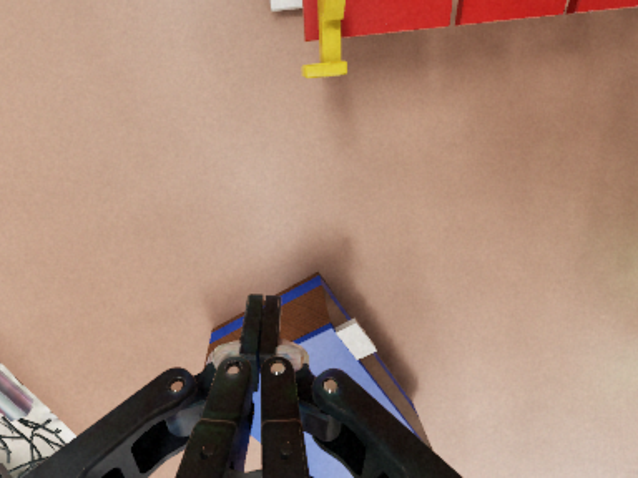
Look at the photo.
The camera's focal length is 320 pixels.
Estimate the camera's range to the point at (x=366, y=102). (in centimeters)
33.0 cm.

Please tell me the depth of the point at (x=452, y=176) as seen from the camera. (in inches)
15.1 in.

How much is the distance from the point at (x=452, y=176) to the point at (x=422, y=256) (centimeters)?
10.8 cm.

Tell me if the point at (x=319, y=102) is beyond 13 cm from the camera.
Yes.

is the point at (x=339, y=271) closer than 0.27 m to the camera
No.

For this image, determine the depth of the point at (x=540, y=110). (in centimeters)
36.2 cm.

